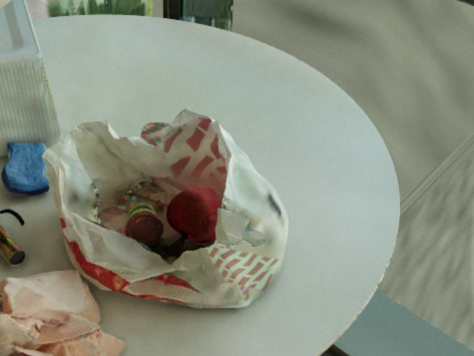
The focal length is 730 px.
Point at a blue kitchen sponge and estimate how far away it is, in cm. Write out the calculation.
Position in the image: (16, 180)
Edges: (3, 167), (43, 170)
Size in the image = √((43 − 3)² + (170 − 167)²) = 40 px
Real size ≈ 6.2 cm
Distance from the camera = focal length × real size ÷ size in the image = 730 × 6.2 ÷ 40 = 113.2 cm
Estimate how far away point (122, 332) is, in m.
0.91
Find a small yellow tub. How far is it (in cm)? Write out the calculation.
Position in the image: (139, 228)
Edges: (128, 215), (163, 232)
Size in the image = √((163 − 128)² + (232 − 215)²) = 39 px
Real size ≈ 5.6 cm
Distance from the camera = focal length × real size ÷ size in the image = 730 × 5.6 ÷ 39 = 104.8 cm
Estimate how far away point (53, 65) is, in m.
1.38
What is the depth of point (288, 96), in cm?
128.0
